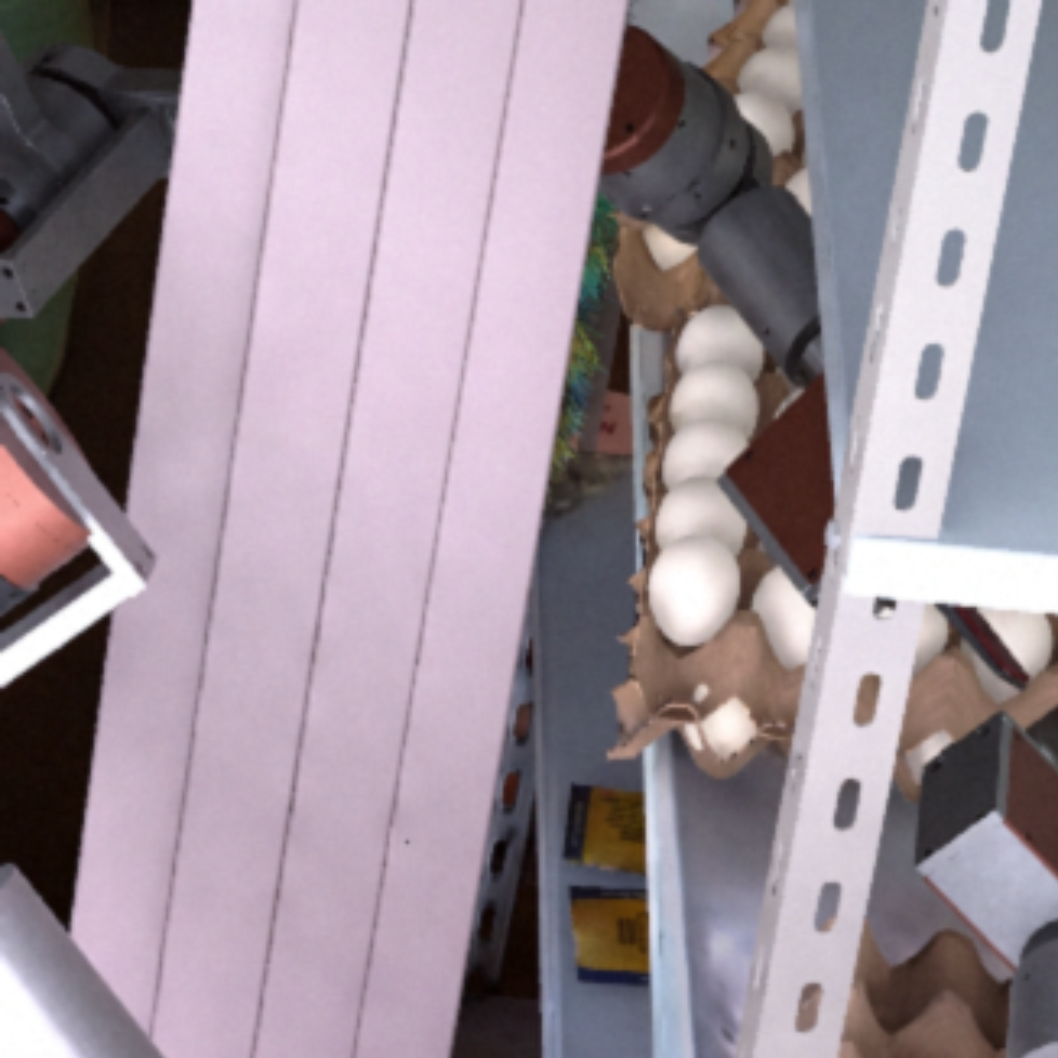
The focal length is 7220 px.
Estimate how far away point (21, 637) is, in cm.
251.4
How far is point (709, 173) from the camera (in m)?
3.184
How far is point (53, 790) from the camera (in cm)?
489.2
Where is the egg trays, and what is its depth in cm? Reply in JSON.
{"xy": [715, 748], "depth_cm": 334.0}
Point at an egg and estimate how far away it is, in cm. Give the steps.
Position in the image: (692, 589)
Edges: (649, 590), (739, 590)
Apparent size = 739 − 649 = 90 px
Real size ≈ 4.1 cm
Depth = focal length × real size / apparent size = 7220 × 4.1 / 90 = 328.9 cm
